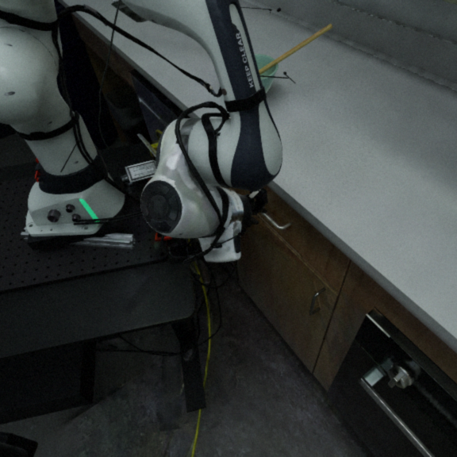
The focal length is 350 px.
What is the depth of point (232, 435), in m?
1.22
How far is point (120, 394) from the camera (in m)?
1.33
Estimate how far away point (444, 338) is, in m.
0.53
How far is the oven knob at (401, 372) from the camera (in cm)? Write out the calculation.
True size ≈ 4.6 cm
Opposite edges: (401, 363), (401, 387)
Size in pixels = 387 - 363 = 24 px
Depth = focal length · true size / size in pixels = 350 · 4.6 / 24 = 67.1 cm
